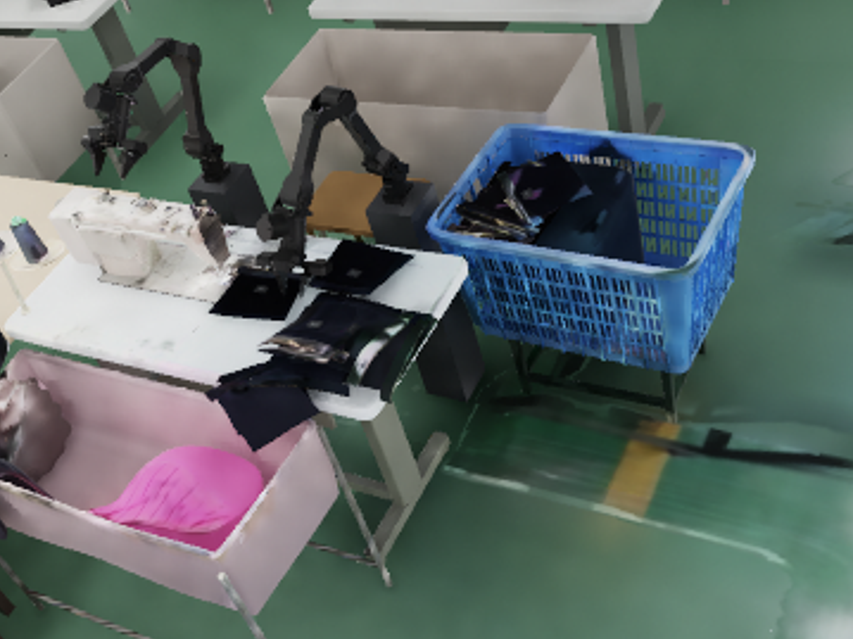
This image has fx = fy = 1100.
[request] width of the blue basket at <666, 321>?
[reply] 2.5ft
[request] How far off is the white sewing machine at <115, 248> from whoever took this picture?
[reply] 9.5ft
